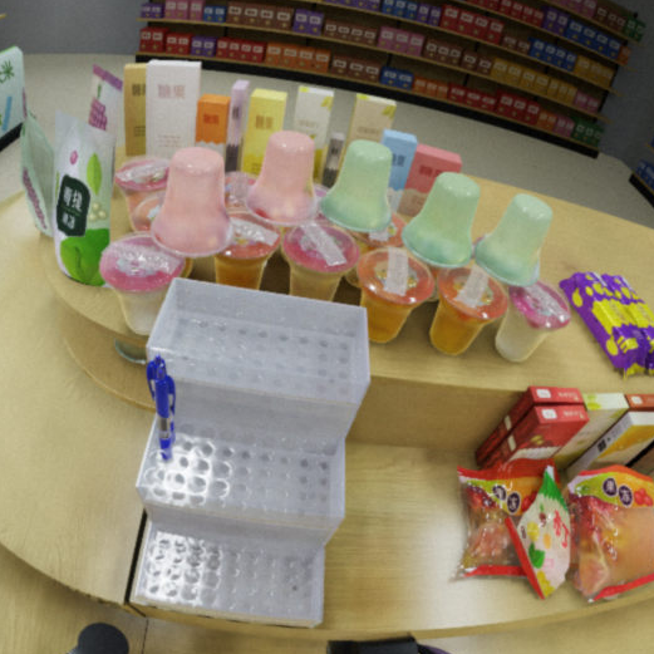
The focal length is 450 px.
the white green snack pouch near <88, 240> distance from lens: 0.462 meters
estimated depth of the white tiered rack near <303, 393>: 0.376 meters
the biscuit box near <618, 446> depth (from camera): 0.527 meters
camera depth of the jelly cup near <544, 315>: 0.474 meters
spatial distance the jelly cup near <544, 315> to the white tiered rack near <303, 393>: 0.290 meters
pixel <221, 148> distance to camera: 0.706 meters
